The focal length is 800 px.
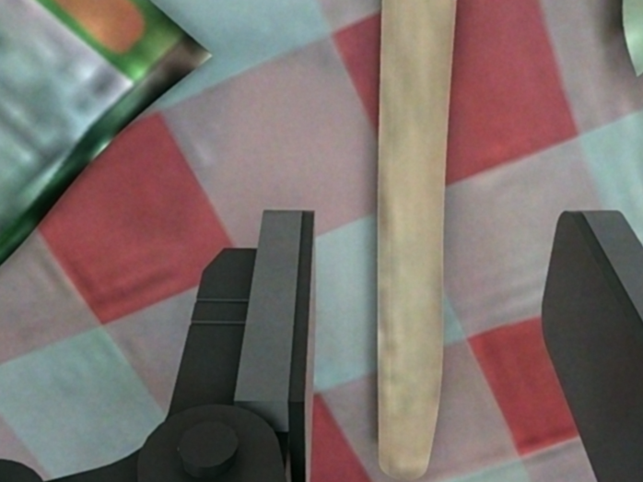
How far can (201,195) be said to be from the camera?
18.2 centimetres

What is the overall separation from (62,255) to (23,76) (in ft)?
0.153

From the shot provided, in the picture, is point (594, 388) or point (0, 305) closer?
point (594, 388)

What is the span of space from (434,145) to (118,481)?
10.5 centimetres

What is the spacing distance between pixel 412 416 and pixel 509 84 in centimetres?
8.0

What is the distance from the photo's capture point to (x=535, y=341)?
19.8 centimetres

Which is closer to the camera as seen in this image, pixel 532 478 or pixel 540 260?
pixel 540 260

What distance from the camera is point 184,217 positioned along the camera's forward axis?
0.604ft

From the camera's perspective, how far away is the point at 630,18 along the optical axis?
0.148 meters

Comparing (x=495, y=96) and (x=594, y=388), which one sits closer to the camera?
(x=594, y=388)

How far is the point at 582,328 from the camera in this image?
99 mm

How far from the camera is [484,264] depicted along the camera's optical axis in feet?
0.616

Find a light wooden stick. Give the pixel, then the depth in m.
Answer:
[421, 179], 0.163 m

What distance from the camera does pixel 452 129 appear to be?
17.3cm

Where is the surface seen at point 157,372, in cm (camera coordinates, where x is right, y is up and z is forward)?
(-4.2, -3.3, 20.5)

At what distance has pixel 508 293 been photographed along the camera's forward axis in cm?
19.1

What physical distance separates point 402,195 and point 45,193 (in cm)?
8.0

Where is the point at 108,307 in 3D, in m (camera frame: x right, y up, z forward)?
(-0.052, -0.016, 0.196)
